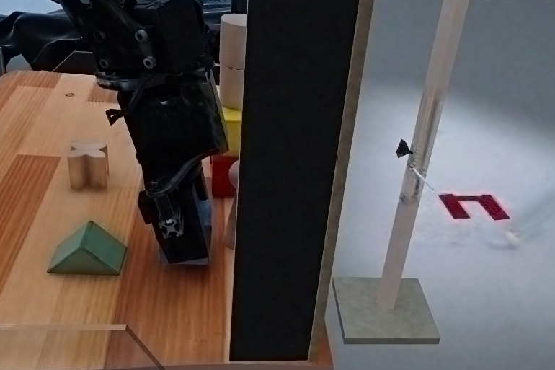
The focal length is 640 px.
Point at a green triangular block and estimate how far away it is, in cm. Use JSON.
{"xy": [68, 254], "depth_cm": 36.7}
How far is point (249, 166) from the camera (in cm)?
27.4
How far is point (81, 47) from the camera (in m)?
0.72
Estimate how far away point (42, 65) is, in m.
0.71
